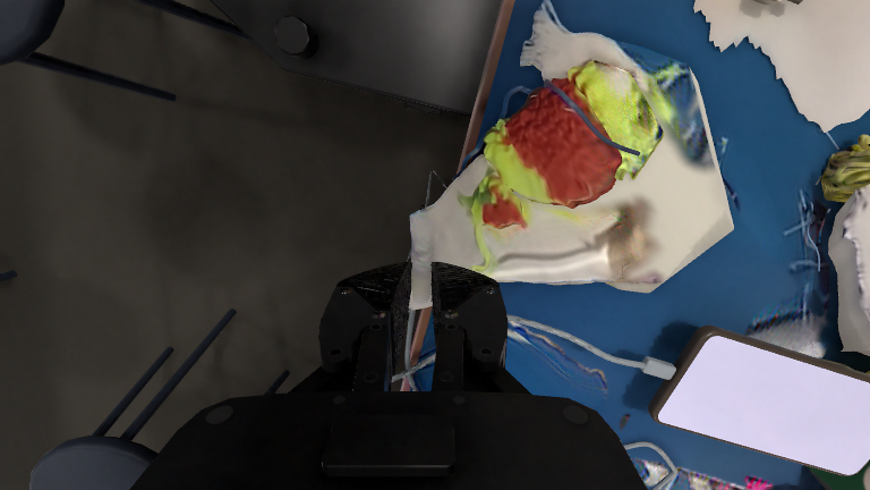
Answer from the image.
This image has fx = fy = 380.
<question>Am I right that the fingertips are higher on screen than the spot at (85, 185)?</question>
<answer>No.</answer>
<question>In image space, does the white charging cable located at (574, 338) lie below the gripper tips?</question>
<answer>Yes.</answer>
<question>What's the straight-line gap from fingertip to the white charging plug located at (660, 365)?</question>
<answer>Distance from the claw tips to the white charging plug located at (660, 365) is estimated at 161 millimetres.</answer>
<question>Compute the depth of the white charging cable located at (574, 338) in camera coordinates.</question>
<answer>The distance between the lens and the white charging cable located at (574, 338) is 232 millimetres.</answer>
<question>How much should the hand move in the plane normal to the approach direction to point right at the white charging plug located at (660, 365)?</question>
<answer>In the tool frame, pointing the fingers straight at the white charging plug located at (660, 365) calls for a shift of 146 millimetres right and 67 millimetres down.</answer>
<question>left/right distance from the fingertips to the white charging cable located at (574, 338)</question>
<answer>Seen from the wrist camera, the white charging cable located at (574, 338) is offset from the fingertips by 92 millimetres right.</answer>
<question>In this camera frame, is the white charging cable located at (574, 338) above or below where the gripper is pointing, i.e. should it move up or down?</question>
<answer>Seen from the hand camera, aiming at the white charging cable located at (574, 338) calls for a shift down.</answer>
